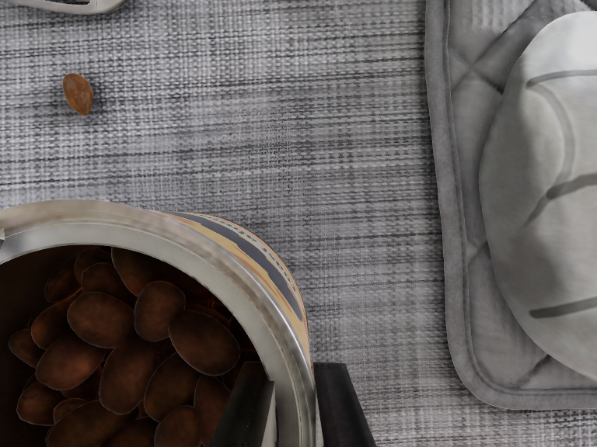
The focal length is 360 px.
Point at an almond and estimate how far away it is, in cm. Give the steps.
Position in the image: (136, 352)
Endpoints: (105, 363), (148, 382)
Apparent size = sqrt((148 - 105)**2 + (382 - 363)**2) = 47 px
True size ~ 1.2 cm
Depth = focal length * true size / apparent size = 360 * 1.2 / 47 = 9.2 cm
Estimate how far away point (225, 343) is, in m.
0.085
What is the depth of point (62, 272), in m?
0.100
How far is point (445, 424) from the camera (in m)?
0.166
